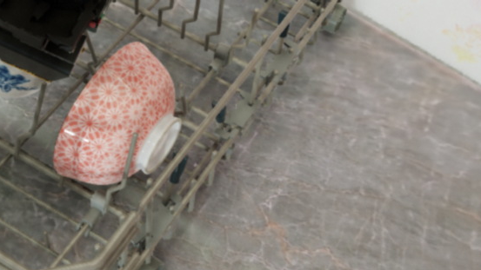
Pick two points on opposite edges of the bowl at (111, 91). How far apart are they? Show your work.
Actual span ≈ 10.3 cm
Edge pixels: (84, 182), (162, 65)
Apparent span = √((162 − 84)² + (182 − 65)²) = 141 px
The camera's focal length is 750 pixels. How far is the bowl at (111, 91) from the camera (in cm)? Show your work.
Distance from the camera = focal length × actual span / apparent span = 750 × 10.3 / 141 = 54.8 cm
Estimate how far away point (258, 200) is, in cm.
64.8
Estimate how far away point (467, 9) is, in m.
0.71
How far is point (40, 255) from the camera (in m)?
0.59
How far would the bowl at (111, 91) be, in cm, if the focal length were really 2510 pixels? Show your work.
Distance from the camera = focal length × actual span / apparent span = 2510 × 10.3 / 141 = 183.4 cm
